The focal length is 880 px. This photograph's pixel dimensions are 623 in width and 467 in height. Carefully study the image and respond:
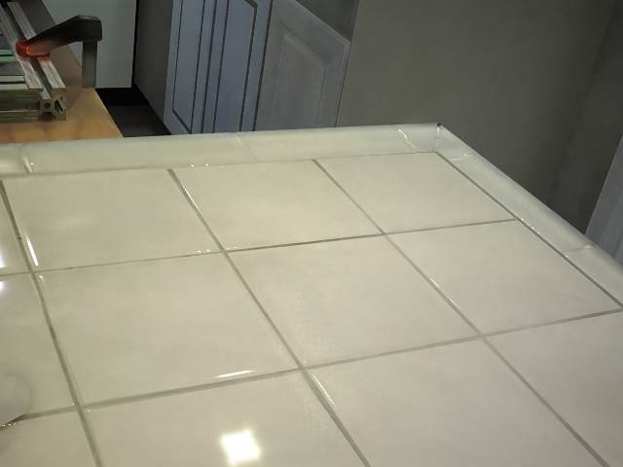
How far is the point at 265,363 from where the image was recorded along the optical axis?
0.437m

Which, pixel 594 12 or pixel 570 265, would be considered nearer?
pixel 570 265

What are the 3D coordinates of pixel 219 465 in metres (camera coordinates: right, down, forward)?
(-0.039, 0.098, 0.373)

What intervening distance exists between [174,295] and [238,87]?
1.647 m

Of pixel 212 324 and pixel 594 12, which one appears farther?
pixel 594 12

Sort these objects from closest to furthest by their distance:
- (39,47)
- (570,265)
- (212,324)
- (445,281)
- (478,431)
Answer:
(478,431)
(212,324)
(445,281)
(570,265)
(39,47)

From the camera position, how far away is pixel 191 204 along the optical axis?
0.564 metres

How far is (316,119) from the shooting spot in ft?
5.709

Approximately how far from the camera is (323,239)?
552 mm

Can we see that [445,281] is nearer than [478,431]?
No

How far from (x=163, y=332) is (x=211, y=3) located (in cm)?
184.3

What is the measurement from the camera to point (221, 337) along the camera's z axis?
0.449 meters

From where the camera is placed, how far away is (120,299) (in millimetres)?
463

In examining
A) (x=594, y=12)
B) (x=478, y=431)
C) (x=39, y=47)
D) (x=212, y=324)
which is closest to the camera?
(x=478, y=431)

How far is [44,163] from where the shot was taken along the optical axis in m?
0.578

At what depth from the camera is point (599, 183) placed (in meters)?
1.901

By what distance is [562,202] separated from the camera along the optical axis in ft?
6.585

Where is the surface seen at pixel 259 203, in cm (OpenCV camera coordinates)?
(-3.4, -2.0, 57.8)

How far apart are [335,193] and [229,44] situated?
5.123ft

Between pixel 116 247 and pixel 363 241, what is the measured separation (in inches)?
6.09

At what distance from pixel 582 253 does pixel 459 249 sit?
3.48 inches

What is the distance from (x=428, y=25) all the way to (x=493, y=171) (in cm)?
102.7

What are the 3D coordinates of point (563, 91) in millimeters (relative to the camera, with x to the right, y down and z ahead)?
(535, -301, 1875)
